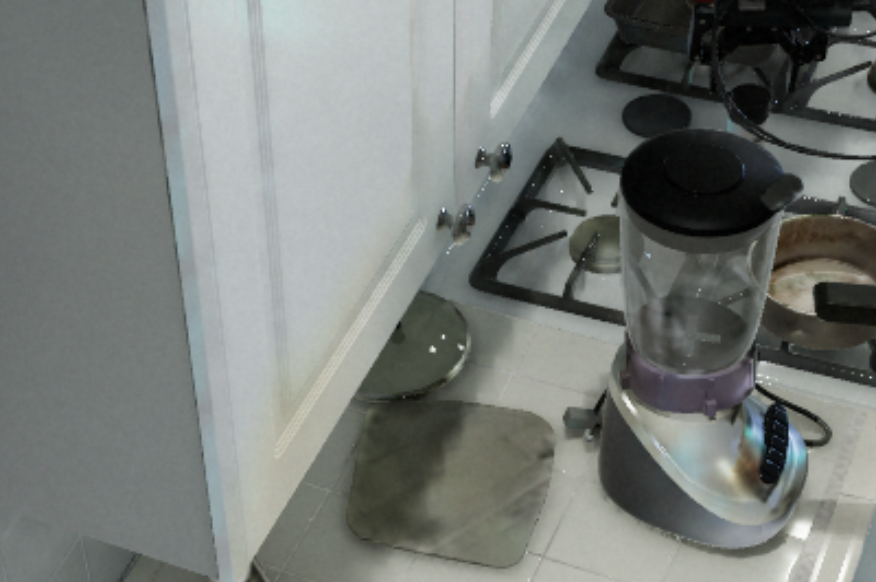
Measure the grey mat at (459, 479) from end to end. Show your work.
True size ≈ 19.0 cm
Edge pixels: (357, 461), (547, 496)
Apparent size = √((547 - 357)² + (496 - 461)²) = 193 px
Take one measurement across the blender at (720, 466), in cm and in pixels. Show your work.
True size ≈ 19.2 cm
Edge pixels: (602, 422), (798, 496)
Apparent size = √((798 - 602)² + (496 - 422)²) = 210 px
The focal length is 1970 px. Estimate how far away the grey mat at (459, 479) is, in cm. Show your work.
Depth = focal length × true size / apparent size = 1970 × 19.0 / 193 = 193.9 cm
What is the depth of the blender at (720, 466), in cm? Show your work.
Depth = focal length × true size / apparent size = 1970 × 19.2 / 210 = 180.1 cm
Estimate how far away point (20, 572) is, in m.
1.678
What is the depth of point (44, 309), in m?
1.169
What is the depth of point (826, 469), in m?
1.913
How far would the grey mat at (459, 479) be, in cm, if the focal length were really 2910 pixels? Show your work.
Depth = focal length × true size / apparent size = 2910 × 19.0 / 193 = 286.5 cm
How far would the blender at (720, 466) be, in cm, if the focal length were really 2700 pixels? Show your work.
Depth = focal length × true size / apparent size = 2700 × 19.2 / 210 = 246.9 cm
